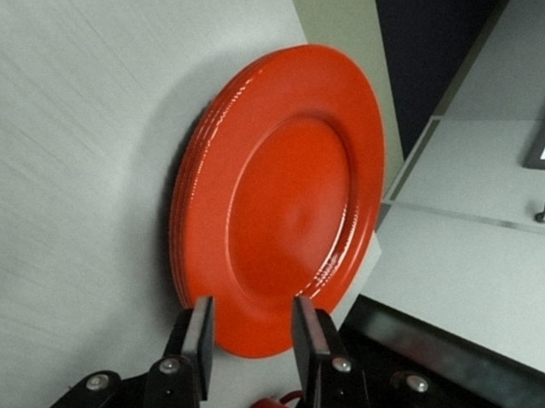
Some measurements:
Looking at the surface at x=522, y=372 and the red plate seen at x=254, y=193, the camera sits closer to the red plate seen at x=254, y=193.
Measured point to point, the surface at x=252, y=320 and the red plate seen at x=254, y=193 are 106 mm apart.
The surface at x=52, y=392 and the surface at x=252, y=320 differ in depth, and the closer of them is the surface at x=52, y=392.
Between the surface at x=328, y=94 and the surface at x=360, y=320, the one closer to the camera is the surface at x=328, y=94.
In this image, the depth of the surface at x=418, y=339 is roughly 450 mm.
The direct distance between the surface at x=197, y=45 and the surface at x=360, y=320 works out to 460 mm.
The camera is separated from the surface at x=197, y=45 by 201 mm.
